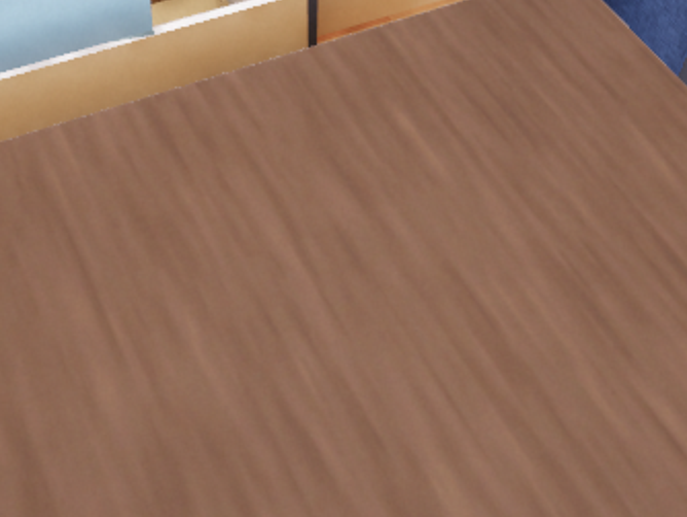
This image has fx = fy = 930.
Operator: If you stretched a string from the surface at <169, 9> straight to the surface at <284, 468>, how long would it be?
A. 2685 mm
B. 748 mm
C. 1417 mm
D. 395 mm
Robot: B
Operator: distance from camera to the surface at <77, 242>?
A. 627 mm
B. 920 mm
C. 291 mm
D. 428 mm
Robot: A
Operator: Determine whether the surface at <169, 9> is located at a distance greater than 760 mm from the camera.
A. Yes
B. No
Robot: A
Operator: in the picture how much farther away the surface at <268, 122> is than the surface at <284, 468>
A. 161 mm
B. 683 mm
C. 78 mm
D. 332 mm
Robot: A
Operator: So how far away from us is the surface at <616, 423> in this picture?
A. 559 mm
B. 266 mm
C. 810 mm
D. 385 mm
Robot: A
Operator: How far does the surface at <642, 48> lie from the point of view of this shot?
A. 2045 mm
B. 763 mm
C. 1249 mm
D. 466 mm
Robot: B
Operator: Distance, the surface at <29, 165> to the surface at <77, 242>?
A. 49 mm
B. 79 mm
C. 126 mm
D. 31 mm
Robot: B
